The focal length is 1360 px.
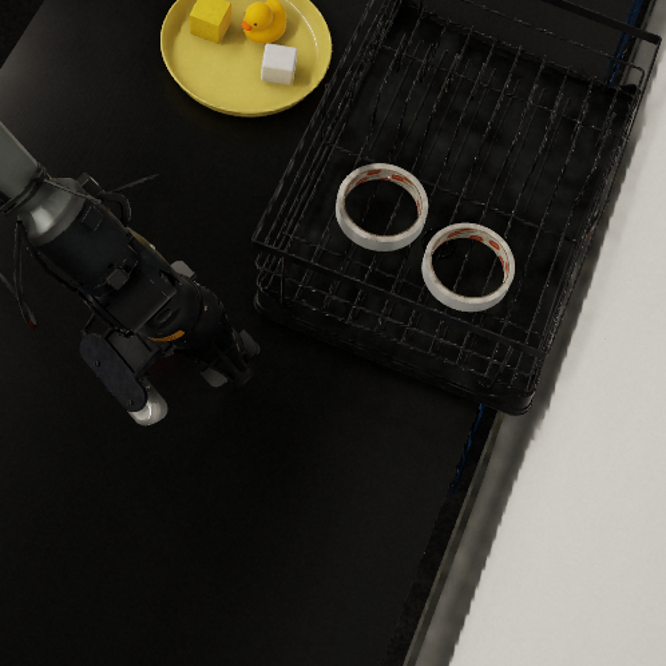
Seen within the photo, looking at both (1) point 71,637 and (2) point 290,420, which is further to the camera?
(2) point 290,420

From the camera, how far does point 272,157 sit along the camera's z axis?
1443 mm

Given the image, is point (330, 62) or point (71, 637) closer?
point (71, 637)

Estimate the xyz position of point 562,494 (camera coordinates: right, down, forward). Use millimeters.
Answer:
(159, 112, 938)

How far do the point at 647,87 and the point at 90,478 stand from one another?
2.752ft

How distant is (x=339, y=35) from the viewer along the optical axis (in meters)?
1.522

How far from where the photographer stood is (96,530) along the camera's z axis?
4.090 ft

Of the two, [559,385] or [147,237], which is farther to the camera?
[147,237]

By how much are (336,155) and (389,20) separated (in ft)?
0.593

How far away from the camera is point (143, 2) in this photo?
1517mm

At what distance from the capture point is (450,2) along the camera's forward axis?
1.559m

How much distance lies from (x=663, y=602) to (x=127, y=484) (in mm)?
816

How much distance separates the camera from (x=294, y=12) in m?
1.523

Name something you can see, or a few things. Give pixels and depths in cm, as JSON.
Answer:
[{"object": "yellow cube", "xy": [205, 11], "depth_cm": 147.0}, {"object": "white tape roll", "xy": [421, 207], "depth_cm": 136.6}, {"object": "yellow rubber duck", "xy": [261, 19], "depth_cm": 146.8}, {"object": "white cube", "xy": [273, 63], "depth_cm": 145.5}, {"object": "black dish rack", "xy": [540, 133], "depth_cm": 147.8}]

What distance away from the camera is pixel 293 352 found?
1345 millimetres

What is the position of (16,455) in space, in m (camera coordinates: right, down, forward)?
(-0.293, 0.114, 1.271)

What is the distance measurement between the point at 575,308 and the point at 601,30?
334 millimetres

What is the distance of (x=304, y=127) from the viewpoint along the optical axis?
4.802ft
